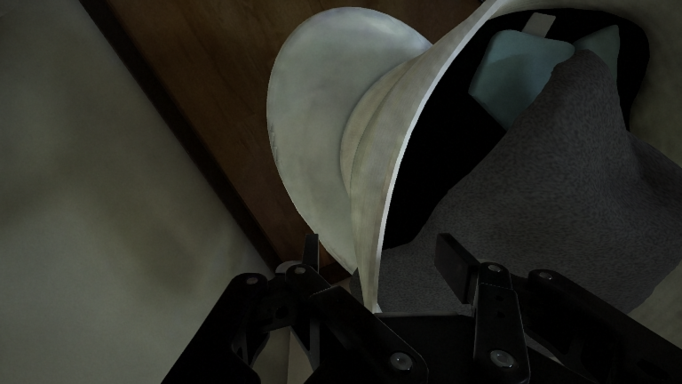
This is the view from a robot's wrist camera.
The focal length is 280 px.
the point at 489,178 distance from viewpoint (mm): 200
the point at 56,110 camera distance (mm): 452
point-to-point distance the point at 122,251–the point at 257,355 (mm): 487
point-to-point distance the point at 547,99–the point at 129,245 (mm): 598
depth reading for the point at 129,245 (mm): 474
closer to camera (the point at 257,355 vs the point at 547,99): point at 257,355
